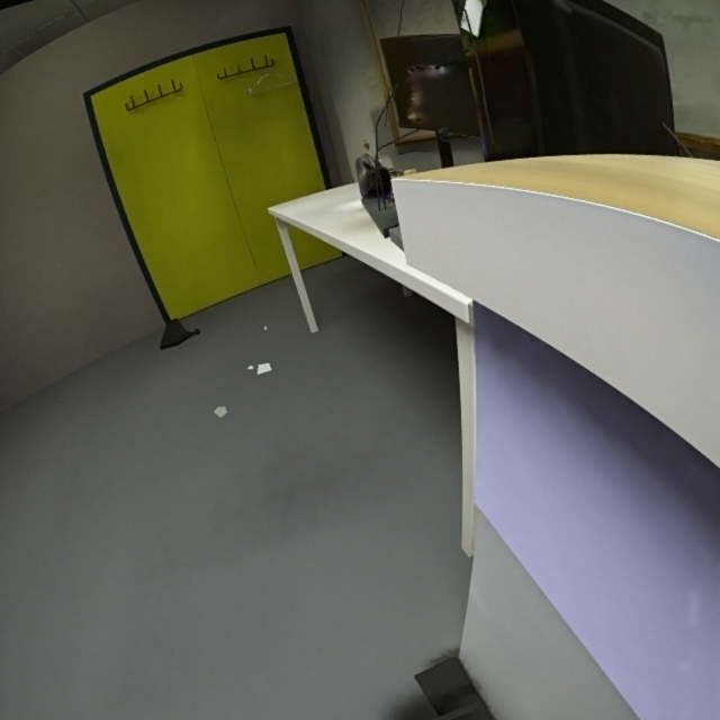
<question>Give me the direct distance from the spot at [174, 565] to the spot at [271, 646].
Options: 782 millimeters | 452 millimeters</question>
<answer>452 millimeters</answer>
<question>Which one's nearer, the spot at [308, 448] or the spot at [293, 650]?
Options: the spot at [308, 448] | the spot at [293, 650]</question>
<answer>the spot at [293, 650]</answer>
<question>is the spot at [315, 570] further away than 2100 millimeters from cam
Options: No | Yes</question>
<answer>No</answer>
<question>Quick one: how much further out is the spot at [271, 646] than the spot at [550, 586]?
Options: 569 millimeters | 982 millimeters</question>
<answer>569 millimeters</answer>
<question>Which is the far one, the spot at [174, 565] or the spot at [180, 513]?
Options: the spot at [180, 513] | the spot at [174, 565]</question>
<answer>the spot at [180, 513]</answer>
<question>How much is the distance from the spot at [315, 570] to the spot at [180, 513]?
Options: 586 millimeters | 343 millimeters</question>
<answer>586 millimeters</answer>
